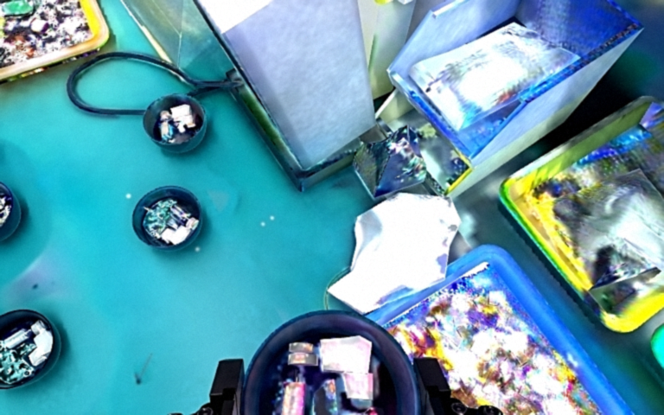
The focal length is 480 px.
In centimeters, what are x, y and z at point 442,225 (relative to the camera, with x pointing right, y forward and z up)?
(10.4, 45.1, -1.7)

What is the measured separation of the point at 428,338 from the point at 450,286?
0.053 metres

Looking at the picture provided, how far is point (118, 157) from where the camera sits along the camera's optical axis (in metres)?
0.494

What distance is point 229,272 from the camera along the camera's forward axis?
0.450m

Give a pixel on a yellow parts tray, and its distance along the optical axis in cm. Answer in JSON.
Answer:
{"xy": [22, 67], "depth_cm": 50.1}

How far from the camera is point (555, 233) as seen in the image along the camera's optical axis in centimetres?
47.7

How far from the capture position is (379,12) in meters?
0.419

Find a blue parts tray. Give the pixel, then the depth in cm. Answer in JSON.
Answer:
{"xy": [581, 362], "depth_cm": 40.7}

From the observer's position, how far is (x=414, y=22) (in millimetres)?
480

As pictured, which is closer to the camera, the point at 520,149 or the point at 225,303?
the point at 225,303

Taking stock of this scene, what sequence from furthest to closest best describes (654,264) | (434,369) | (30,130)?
(30,130)
(654,264)
(434,369)

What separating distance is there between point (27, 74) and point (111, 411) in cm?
37.4

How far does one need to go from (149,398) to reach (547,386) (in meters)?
0.339

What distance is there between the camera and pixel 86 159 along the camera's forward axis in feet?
1.613

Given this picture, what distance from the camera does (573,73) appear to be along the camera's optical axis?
0.381m

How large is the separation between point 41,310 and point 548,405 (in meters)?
0.450

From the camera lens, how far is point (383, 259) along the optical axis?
1.423 ft

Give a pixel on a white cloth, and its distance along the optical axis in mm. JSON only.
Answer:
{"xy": [419, 243], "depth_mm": 432}

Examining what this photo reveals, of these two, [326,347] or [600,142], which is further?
[600,142]

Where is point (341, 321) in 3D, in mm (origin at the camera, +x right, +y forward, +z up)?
(3, 181, -43)
